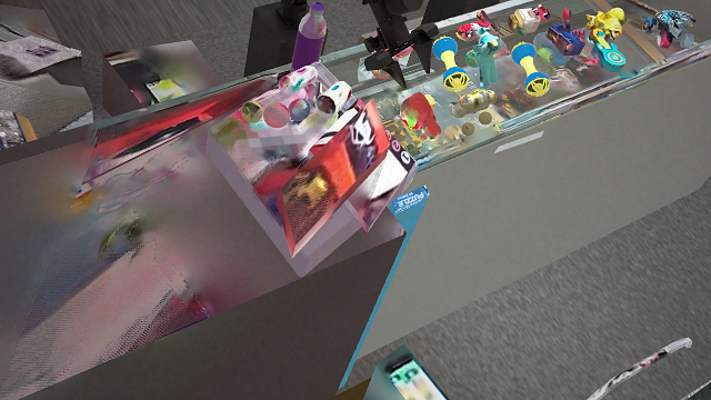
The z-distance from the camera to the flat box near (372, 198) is 1.78 meters.
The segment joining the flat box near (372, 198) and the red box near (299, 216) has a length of 0.19 meters.
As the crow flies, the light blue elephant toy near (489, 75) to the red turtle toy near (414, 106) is 0.29 meters.
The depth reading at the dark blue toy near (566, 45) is 2.34 meters.
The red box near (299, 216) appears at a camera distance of 1.66 meters.
